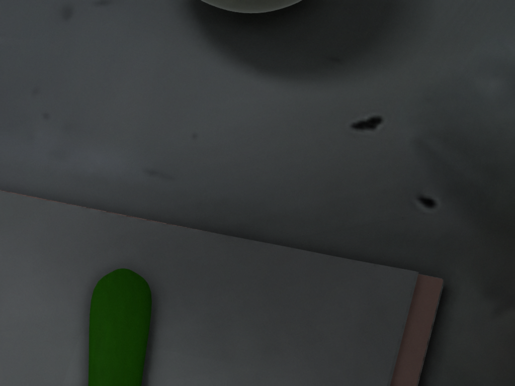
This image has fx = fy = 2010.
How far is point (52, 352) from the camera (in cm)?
87.1
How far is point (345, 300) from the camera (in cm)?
88.8
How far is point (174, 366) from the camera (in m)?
0.866
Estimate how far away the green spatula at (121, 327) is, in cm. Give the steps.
Real size ≈ 2.6 cm
Edge pixels: (89, 326), (149, 328)
Size in pixels = √((149 − 89)² + (328 − 326)²) = 60 px
Distance from the camera = focal length × real size / size in pixels = 2010 × 2.6 / 60 = 87.1 cm
